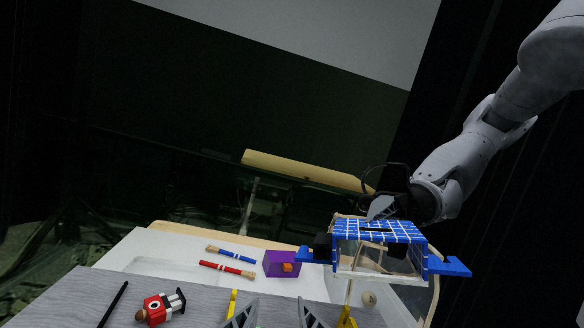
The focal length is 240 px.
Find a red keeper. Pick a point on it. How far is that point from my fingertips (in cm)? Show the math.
Where the fingertips would meet: pixel (279, 309), depth ≈ 13.8 cm
Red keeper: pixel (157, 315), depth ≈ 27.0 cm
Ahead = object depth - fingertip depth = 27.0 - 13.8 = 13.2 cm
Right of the fingertips ≈ -14.5 cm
Down from the fingertips ≈ 8.7 cm
Distance = √(ahead² + right² + down²) = √(13.2² + (-14.5)² + 8.7²) = 21.5 cm
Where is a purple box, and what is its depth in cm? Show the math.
Location: (286, 263)
Opposite edges: (282, 250), (282, 277)
Size in pixels = 277 - 250 = 27 px
True size ≈ 7.3 cm
Depth = focal length × true size / size in pixels = 240 × 7.3 / 27 = 64.9 cm
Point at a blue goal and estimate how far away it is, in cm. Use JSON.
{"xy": [416, 245], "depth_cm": 25.6}
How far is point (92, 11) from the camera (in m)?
1.071
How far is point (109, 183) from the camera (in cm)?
153.1
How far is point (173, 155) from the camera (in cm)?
145.6
